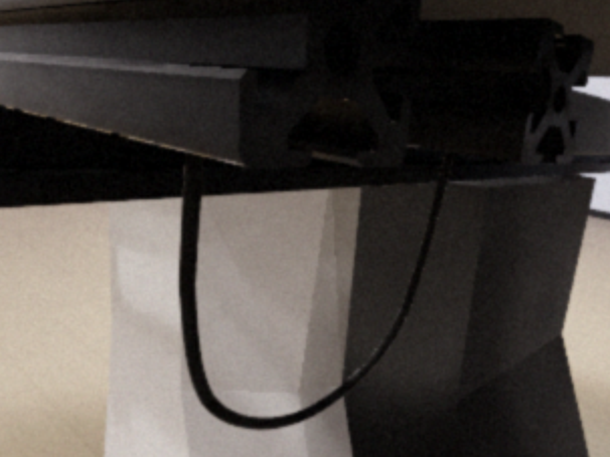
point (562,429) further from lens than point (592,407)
Nope
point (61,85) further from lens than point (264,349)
Nope
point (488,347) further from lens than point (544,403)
Nope
